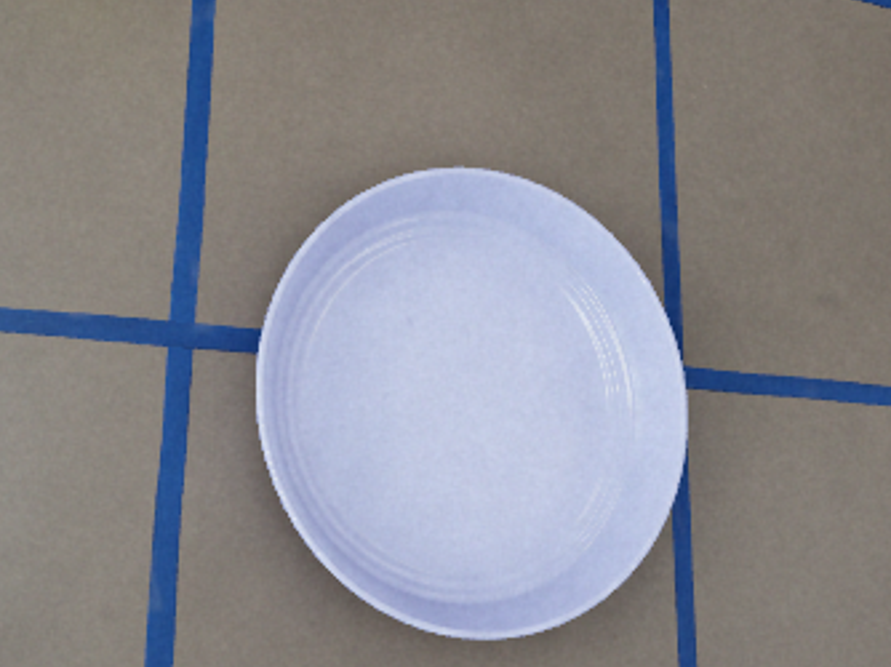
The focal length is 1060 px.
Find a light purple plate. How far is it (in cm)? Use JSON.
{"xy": [436, 484], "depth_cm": 45.4}
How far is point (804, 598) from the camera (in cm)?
51.6
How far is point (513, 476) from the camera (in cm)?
46.8
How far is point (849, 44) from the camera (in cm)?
60.5
